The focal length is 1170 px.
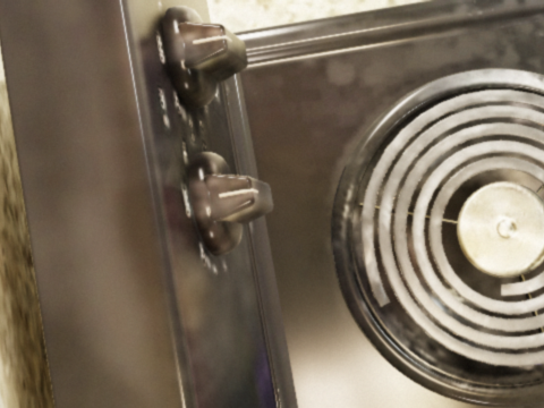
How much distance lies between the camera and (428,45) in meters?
0.801

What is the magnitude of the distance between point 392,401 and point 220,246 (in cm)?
26.6

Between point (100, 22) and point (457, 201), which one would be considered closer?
point (100, 22)

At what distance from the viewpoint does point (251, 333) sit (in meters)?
0.599

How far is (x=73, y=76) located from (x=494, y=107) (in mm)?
364

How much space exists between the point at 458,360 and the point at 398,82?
19.4cm

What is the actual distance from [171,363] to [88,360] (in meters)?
0.035

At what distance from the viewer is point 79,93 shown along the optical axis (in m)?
0.506

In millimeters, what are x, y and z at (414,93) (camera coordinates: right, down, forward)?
(97, -75, 794)

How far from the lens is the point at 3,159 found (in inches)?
25.00

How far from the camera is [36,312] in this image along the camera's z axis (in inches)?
25.94

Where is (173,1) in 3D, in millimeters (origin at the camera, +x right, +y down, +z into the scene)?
(-49, -101, 581)

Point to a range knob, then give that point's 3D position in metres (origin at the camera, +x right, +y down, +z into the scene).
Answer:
[210, 62], at (-0.029, -0.067, 0.556)

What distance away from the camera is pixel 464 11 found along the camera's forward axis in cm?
79.7

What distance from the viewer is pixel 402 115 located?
31.14 inches

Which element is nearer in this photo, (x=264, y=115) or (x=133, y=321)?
(x=133, y=321)

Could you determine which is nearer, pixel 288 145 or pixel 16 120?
pixel 16 120

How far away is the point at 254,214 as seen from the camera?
0.568 metres
